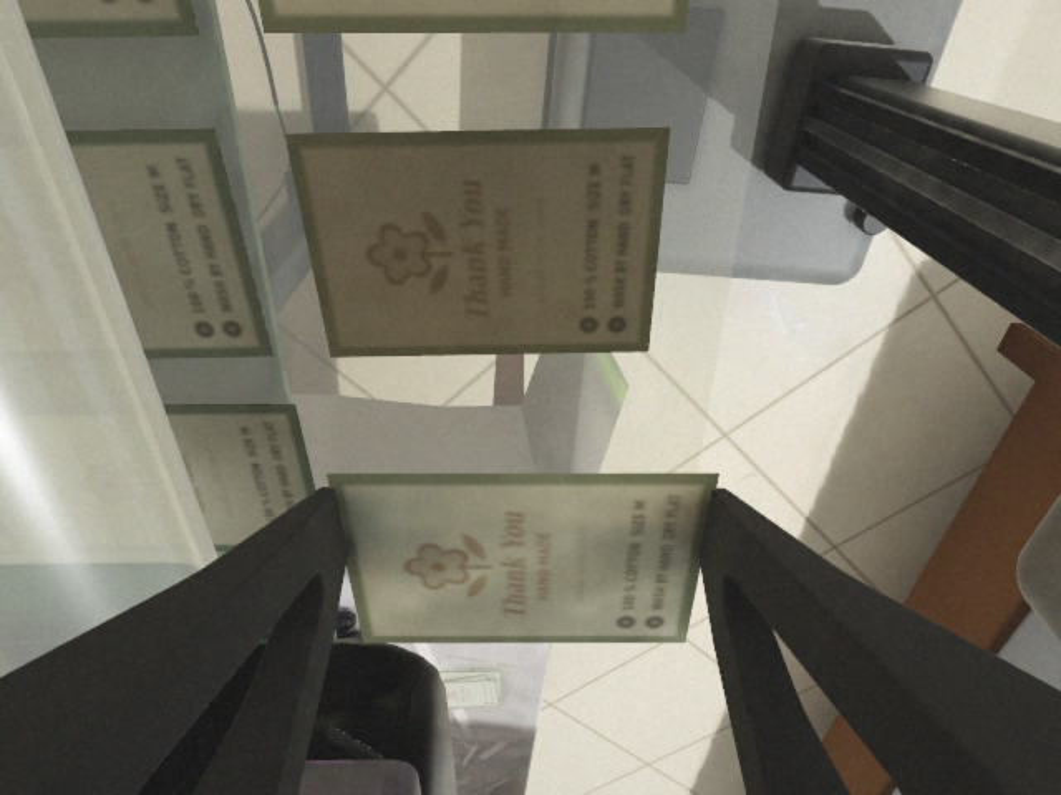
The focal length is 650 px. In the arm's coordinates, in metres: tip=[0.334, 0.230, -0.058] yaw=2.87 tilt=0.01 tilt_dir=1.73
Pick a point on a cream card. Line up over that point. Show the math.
Cream card: pixel (418, 282)
Where the gripper would land: (523, 411)
Offset right in the image ~ -0.019 m
Offset up in the image ~ 0.032 m
Image right, in the arm's axes = (cos(yaw), sin(yaw)) = (cos(2.87), sin(2.87)) = (-0.963, 0.268)
Image up, in the arm's axes = (-sin(yaw), cos(yaw)) = (-0.268, -0.963)
Move = offset right * image right + offset up * image up = -0.019 * (-0.963, 0.268) + 0.032 * (-0.268, -0.963) = (0.010, -0.036) m
New position = tip + move = (0.334, 0.230) + (0.010, -0.036) = (0.344, 0.194) m
Length of the move = sqrt(0.010**2 + (-0.036)**2) = 0.037 m
Lined up before moving (within 0.02 m)? 0.037 >= 0.02, so no
